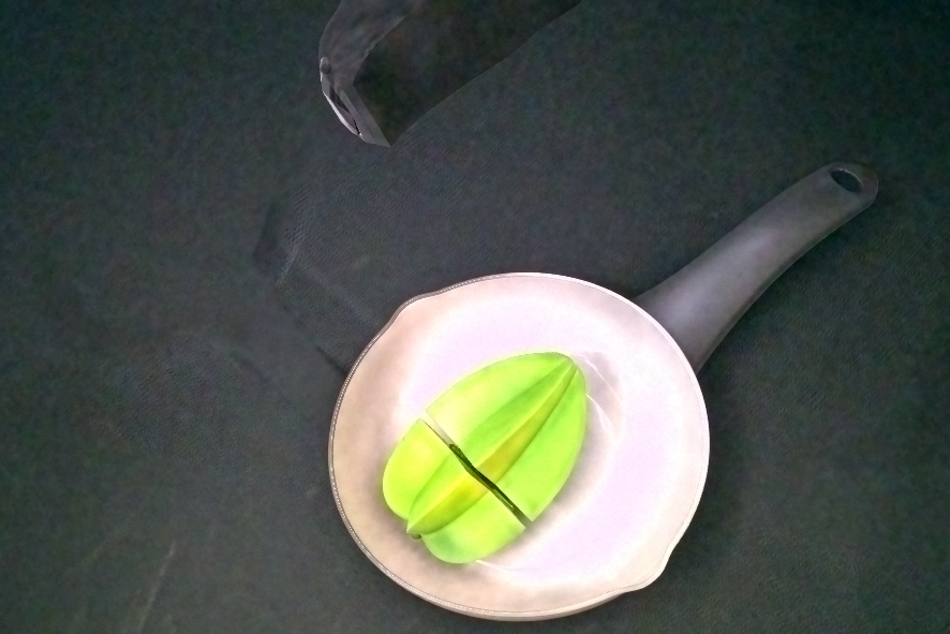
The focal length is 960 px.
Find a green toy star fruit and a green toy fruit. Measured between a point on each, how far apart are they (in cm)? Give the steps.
Green toy star fruit: at (479, 524), depth ≈ 30.5 cm
Green toy fruit: at (533, 451), depth ≈ 30.5 cm
Offset across the image ≈ 2.9 cm
Depth offset = 30.5 − 30.5 = 0.0 cm
Straight-line distance = √(offset across the image² + depth offset²) = √(2.9² + 0.0²) = 2.9 cm
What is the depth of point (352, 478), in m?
0.327
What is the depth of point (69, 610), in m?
0.351
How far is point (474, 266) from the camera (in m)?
0.374
